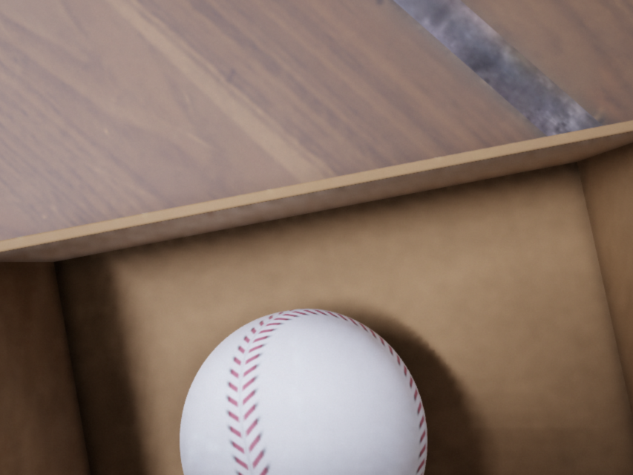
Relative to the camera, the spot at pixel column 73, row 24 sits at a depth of 8.0 in.
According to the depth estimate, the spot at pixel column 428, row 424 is 7.9 in from the camera.
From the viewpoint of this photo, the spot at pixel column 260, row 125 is 8.1 in away.
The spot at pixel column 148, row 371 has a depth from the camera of 7.7 in.
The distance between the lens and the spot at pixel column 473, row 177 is 7.3 in.
